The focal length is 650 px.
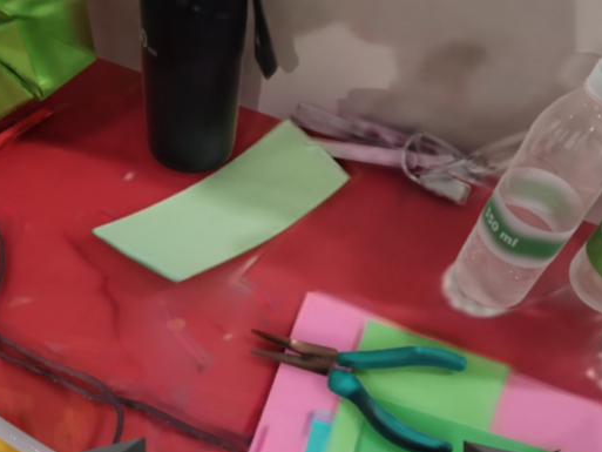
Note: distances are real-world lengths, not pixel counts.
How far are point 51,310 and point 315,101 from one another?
29.7cm

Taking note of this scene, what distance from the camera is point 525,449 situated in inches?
17.65

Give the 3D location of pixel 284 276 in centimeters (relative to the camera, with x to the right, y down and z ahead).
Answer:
(-1.3, 4.0, 51.7)

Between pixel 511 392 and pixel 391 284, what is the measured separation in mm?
123

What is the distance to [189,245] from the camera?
50.6 centimetres

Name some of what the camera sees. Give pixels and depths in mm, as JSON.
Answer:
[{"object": "black water bottle", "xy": [197, 95], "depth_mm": 503}, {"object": "light green paper", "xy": [198, 226], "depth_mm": 529}, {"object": "long white stick", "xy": [42, 451], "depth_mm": 282}, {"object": "clear plastic water bottle", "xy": [554, 162], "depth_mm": 409}]

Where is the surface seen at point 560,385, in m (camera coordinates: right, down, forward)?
(0.198, 0.122, 0.490)

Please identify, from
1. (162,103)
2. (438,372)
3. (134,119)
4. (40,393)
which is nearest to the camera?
(40,393)

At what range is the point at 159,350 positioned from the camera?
1.504 feet

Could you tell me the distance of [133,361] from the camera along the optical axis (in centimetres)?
45.0

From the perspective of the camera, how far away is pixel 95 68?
2.119 feet

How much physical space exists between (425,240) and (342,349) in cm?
14.2

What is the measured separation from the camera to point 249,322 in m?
0.485

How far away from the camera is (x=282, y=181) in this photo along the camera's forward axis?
579 mm

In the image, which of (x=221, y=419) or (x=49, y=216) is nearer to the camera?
(x=221, y=419)

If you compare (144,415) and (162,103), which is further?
(162,103)

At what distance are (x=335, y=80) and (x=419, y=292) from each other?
20.2 cm

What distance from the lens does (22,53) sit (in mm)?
498
